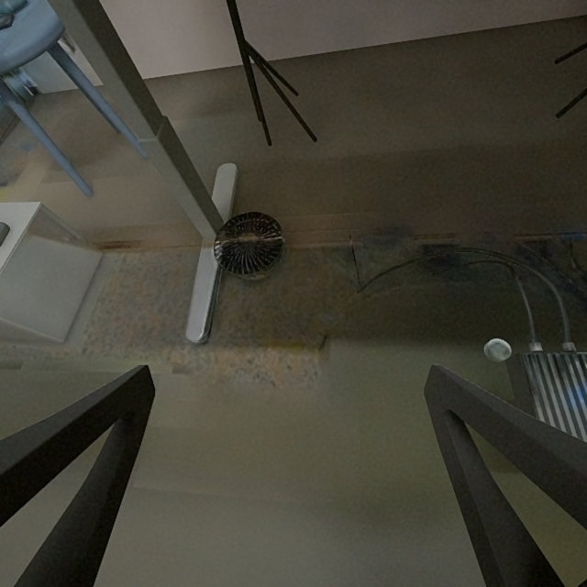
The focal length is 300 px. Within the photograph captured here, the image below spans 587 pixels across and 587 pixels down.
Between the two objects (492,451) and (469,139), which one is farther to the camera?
(469,139)

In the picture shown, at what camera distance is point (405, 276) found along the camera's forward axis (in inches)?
32.58

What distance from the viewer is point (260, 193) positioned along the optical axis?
105.3 centimetres

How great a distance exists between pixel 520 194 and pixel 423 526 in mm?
899

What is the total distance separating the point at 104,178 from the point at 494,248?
1.41 metres

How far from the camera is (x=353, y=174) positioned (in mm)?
1025

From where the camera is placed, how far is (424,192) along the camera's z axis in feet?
3.10

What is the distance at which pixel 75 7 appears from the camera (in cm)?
44.5

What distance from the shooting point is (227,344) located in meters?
0.82

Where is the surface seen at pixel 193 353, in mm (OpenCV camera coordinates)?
(-269, 163, 821)

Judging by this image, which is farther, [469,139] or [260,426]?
[469,139]

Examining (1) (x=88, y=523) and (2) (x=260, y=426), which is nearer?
(1) (x=88, y=523)

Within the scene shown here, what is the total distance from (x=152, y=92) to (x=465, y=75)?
4.531 feet

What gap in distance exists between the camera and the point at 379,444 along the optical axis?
65.9 centimetres

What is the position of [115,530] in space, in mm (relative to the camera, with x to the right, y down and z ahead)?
(-390, 518, 663)

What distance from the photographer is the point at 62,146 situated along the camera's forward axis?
4.507 feet

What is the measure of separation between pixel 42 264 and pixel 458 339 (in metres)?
1.11
